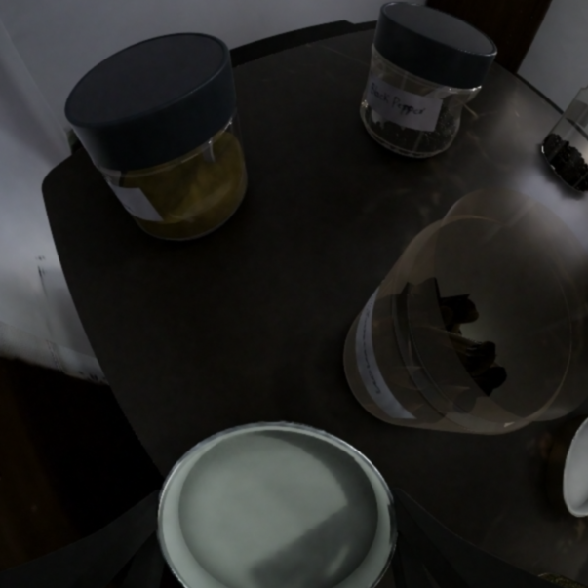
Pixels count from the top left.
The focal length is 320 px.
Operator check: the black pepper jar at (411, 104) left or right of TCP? right
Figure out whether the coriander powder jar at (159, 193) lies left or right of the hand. left
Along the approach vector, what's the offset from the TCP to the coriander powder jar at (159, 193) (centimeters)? roughly 8.4 cm
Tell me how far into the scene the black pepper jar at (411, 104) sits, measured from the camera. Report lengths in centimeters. roughly 18.2 cm
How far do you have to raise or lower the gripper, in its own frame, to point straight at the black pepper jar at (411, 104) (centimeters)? 17.3 cm up
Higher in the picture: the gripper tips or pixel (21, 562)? the gripper tips
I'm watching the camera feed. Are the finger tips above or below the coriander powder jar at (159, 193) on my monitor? below
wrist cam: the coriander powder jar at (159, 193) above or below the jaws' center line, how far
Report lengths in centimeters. 10.6 cm up
